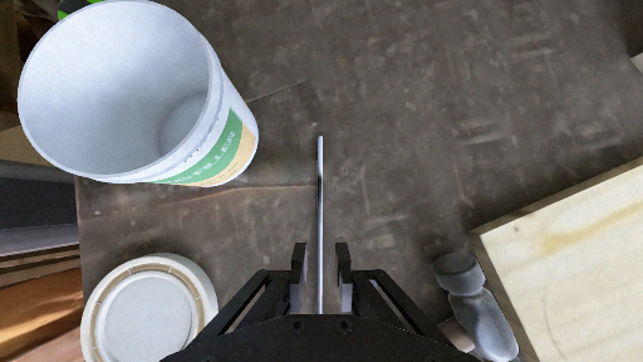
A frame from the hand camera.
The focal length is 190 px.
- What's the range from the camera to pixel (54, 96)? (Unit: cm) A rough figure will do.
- around 12 cm
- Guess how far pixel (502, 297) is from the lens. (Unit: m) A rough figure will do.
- around 0.17 m
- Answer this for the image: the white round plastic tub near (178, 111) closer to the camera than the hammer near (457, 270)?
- nope
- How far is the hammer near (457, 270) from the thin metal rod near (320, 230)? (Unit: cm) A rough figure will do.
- around 12 cm
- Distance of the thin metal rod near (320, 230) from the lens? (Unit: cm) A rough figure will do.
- around 18 cm
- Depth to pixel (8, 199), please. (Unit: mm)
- around 331 mm
